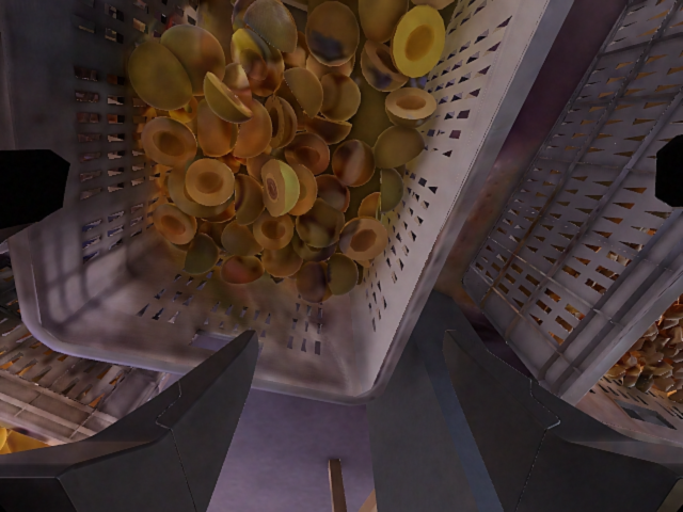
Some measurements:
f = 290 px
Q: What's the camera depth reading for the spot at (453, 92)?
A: 12 inches.
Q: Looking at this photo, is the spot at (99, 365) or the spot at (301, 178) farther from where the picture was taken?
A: The spot at (99, 365).
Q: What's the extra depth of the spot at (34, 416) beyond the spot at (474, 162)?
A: 4 inches.
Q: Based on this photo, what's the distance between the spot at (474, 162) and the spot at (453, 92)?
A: 5 inches.
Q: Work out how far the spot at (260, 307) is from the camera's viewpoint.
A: 16 inches.
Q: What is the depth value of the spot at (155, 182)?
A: 15 inches.
